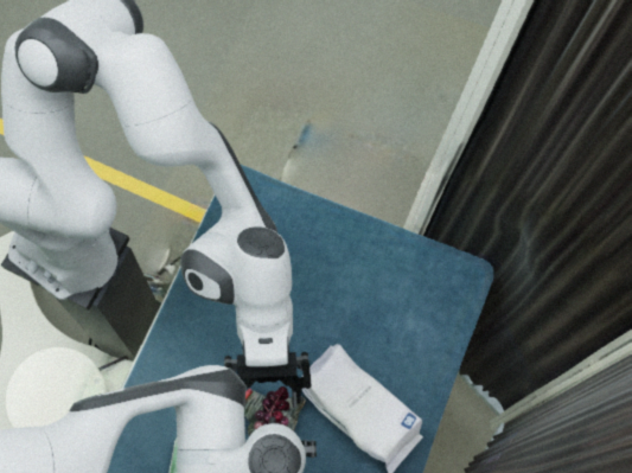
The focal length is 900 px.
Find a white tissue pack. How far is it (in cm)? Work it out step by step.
Pixel: (349, 400)
Opposite edges: (313, 363), (410, 451)
Apparent size = sqrt((410 - 313)^2 + (451 - 363)^2) = 131 px
Physical size ≈ 23.9 cm
Depth = focal length * physical size / apparent size = 900 * 23.9 / 131 = 164.2 cm
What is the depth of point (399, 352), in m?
1.76
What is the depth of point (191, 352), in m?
1.77
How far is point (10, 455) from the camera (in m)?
1.04
